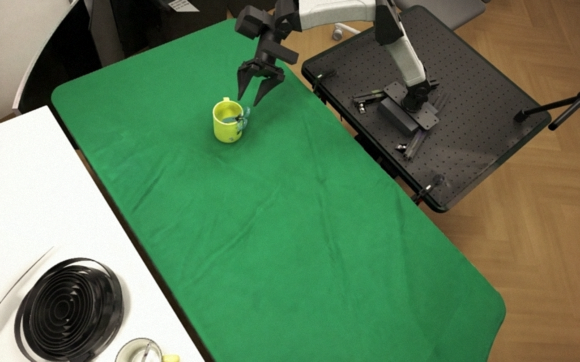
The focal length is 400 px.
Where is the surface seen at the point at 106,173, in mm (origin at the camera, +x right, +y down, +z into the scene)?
(-503, -19, 1087)

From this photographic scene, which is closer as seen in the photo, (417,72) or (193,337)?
(417,72)

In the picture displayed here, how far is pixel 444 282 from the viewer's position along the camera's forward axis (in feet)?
3.536

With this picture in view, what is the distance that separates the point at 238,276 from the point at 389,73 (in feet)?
2.924

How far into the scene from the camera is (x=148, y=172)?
3.637 ft

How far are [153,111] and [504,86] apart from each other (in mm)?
1242

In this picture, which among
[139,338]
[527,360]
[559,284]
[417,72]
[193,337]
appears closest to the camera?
[139,338]

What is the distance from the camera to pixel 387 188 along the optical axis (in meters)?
1.194

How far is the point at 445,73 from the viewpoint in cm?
145.5

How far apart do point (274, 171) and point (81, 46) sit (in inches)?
50.20

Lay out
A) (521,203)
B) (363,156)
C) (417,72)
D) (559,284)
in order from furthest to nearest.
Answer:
(521,203)
(559,284)
(363,156)
(417,72)

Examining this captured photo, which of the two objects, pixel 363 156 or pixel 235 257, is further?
pixel 363 156

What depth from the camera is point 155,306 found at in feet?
3.187

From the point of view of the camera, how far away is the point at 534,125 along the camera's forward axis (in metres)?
1.398

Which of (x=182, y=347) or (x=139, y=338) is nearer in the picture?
(x=139, y=338)

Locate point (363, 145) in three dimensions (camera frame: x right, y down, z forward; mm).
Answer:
(267, -129, 1447)

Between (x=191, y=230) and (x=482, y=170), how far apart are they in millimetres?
919

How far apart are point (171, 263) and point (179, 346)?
0.642ft

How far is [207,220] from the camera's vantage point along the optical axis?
3.496 feet

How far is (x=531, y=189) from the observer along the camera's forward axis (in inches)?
86.26

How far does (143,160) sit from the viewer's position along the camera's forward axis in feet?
3.688

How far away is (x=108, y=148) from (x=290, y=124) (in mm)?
538

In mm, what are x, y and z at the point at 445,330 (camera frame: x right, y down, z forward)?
(396, 380, 1013)
